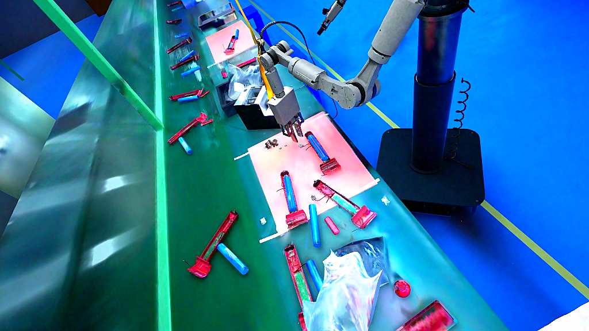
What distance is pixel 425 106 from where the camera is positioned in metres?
1.16

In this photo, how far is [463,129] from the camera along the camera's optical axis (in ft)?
5.20

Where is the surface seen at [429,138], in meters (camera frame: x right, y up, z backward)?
(0.646, 0.127, -1.288)

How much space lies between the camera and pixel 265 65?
2.707 feet

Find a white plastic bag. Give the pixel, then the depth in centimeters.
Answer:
[340, 306], 59.1 centimeters

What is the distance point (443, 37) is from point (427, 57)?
85 mm

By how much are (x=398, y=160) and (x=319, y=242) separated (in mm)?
987

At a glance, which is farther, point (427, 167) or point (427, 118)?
point (427, 167)

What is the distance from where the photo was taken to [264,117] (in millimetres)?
1190

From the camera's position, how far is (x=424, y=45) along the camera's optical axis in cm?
98.4

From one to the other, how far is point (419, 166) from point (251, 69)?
102.9cm

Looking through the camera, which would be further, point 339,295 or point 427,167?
point 427,167

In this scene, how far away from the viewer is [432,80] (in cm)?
106.3

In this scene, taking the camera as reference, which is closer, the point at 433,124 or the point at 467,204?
the point at 433,124

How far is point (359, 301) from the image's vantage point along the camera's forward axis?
613mm

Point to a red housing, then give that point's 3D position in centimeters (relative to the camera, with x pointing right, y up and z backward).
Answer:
[179, 134], at (-61.1, 16.3, -143.2)

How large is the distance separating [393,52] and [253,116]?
71.9cm

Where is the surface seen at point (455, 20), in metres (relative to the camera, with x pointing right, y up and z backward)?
(0.532, 0.479, -0.894)

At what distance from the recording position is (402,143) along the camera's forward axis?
1.65m
